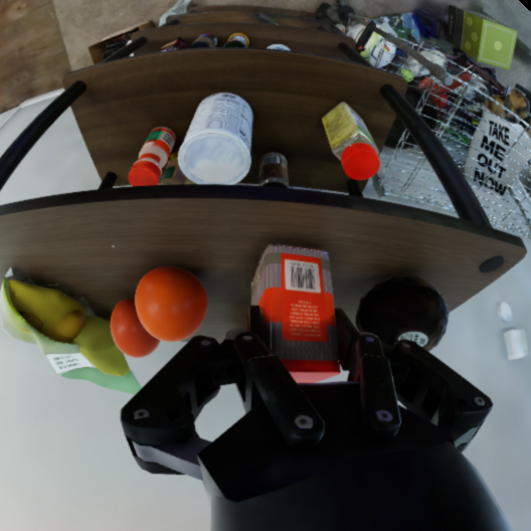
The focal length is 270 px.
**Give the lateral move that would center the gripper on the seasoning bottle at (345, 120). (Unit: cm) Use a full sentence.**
The sideways correction needed to align the end effector with the seasoning bottle at (345, 120) is 11.5 centimetres to the right.

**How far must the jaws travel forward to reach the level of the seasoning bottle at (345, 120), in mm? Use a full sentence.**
To be level with the seasoning bottle at (345, 120), the gripper must still advance 266 millimetres.

